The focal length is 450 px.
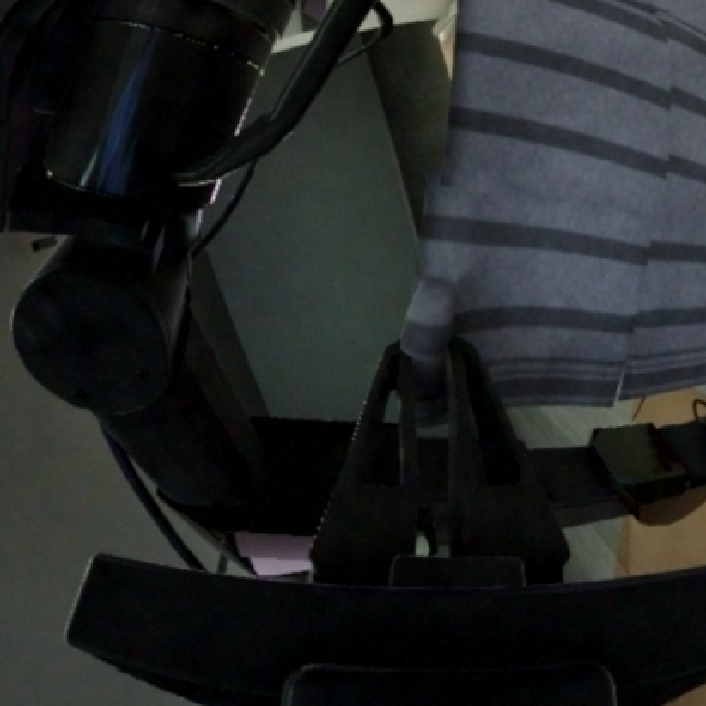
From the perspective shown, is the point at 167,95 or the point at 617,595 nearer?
the point at 617,595

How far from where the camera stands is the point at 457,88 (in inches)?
4.55

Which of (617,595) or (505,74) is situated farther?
(505,74)

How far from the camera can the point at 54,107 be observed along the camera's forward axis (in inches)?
3.75

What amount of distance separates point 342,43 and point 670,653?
0.11 meters

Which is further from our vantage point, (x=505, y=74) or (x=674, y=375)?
(x=674, y=375)

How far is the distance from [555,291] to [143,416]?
0.15 meters

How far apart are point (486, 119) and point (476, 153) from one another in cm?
1.2

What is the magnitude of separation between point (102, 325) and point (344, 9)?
0.361 ft

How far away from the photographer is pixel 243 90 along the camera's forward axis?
0.11 m

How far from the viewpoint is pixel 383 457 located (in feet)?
0.83

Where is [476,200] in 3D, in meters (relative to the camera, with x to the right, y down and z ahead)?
(0.036, -0.046, 0.124)

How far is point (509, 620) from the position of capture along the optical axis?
45 mm

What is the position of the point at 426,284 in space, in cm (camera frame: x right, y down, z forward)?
(2.0, -1.9, 11.9)

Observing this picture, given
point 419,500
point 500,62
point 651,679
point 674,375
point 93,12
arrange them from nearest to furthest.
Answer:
1. point 651,679
2. point 93,12
3. point 500,62
4. point 674,375
5. point 419,500

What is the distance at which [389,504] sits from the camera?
0.241 feet

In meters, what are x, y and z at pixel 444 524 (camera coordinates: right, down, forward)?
(0.054, 0.101, 0.249)

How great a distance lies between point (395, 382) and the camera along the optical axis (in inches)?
4.68

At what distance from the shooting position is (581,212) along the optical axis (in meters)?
0.13

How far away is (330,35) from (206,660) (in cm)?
10.1

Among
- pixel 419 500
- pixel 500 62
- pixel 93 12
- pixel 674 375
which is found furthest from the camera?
pixel 419 500

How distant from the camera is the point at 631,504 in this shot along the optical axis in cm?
28.2

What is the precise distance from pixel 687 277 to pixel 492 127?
9.5cm
